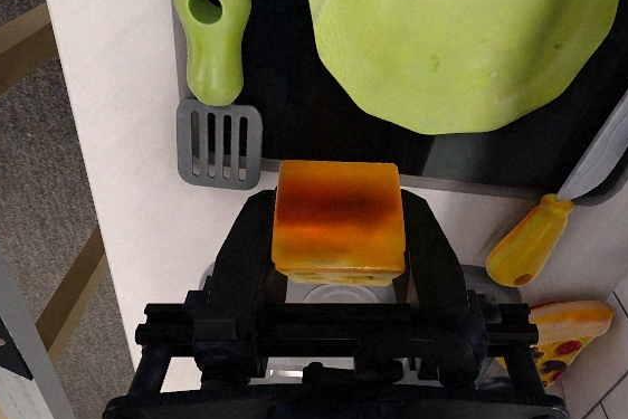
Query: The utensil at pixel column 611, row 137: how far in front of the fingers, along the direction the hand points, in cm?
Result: 4.3 centimetres along the approach axis.
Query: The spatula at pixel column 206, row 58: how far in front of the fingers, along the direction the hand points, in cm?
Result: 3.0 centimetres along the approach axis.
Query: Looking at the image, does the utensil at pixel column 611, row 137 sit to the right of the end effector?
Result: yes
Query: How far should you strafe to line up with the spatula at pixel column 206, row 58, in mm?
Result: It's 43 millimetres left.
